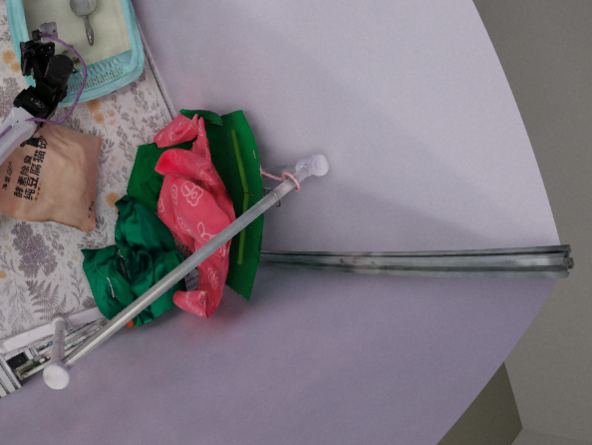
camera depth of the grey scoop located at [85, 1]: 39.8 inches
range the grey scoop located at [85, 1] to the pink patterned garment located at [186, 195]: 29.1 inches
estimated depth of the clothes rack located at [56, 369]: 19.2 inches
